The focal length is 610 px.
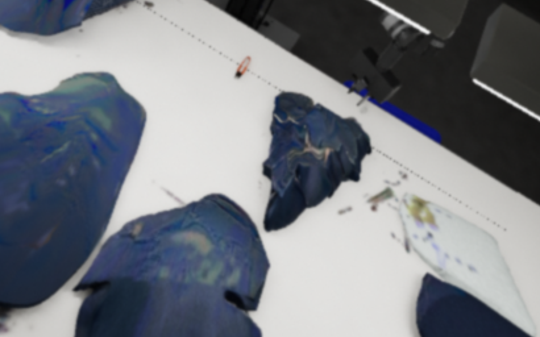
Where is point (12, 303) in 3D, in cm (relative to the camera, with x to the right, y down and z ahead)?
(-58.6, 30.8, 135.6)

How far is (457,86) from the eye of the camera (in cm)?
353.2

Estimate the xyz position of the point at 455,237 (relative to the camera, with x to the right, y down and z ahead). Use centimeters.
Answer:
(54.3, 20.3, 188.1)

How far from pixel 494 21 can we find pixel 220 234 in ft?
2.99

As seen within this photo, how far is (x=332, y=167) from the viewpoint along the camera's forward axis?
70.23 inches

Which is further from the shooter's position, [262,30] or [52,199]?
[262,30]

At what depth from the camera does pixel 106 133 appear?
1.65 meters

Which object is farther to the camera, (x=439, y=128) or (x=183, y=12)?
(x=439, y=128)

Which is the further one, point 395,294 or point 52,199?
point 395,294

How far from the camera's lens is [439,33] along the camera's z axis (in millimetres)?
913

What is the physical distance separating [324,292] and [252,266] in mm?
230

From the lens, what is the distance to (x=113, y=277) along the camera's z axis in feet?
4.77

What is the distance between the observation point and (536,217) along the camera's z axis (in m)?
2.09

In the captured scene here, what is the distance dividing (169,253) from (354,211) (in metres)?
0.60

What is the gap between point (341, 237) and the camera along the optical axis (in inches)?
70.69

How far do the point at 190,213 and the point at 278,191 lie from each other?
24.6 cm

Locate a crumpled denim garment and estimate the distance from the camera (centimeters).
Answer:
(318, 141), 180.1 centimeters

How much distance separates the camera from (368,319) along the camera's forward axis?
5.595 ft
